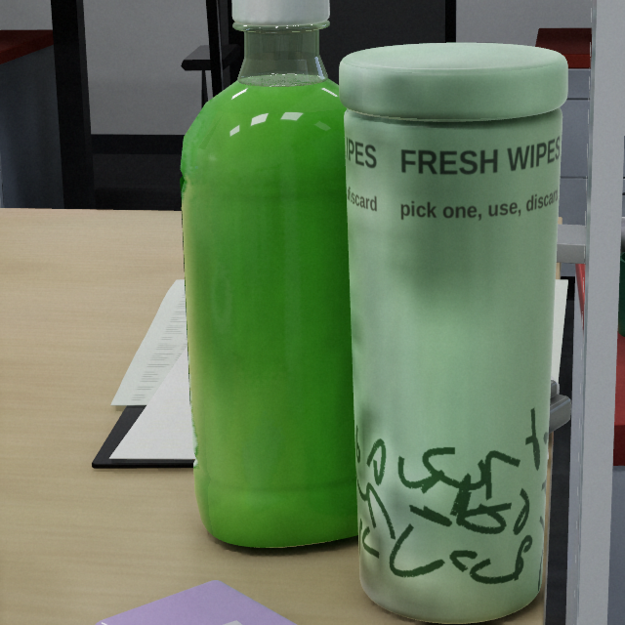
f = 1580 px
Operator: Say the depth of the green canister near (432,263). (Unit: meters)
Robot: about 0.464 m
Operator: Depth of the point at (33,440) from the viewer in meters?
Robot: about 0.668 m
Operator: How far is the point at (33,440) to the green canister near (432,263) in meters?
Robot: about 0.264 m
Operator: Nearer to camera: the point at (214,111), or the point at (526,102)?
Robot: the point at (526,102)
Operator: camera to the point at (401,155) longer than camera to the point at (103,389)? Write 1 for yes and 0 for no.
Robot: 0
Operator: I'd like to know which is nearer the camera: the point at (466,357) or the point at (58,572).
Robot: the point at (466,357)
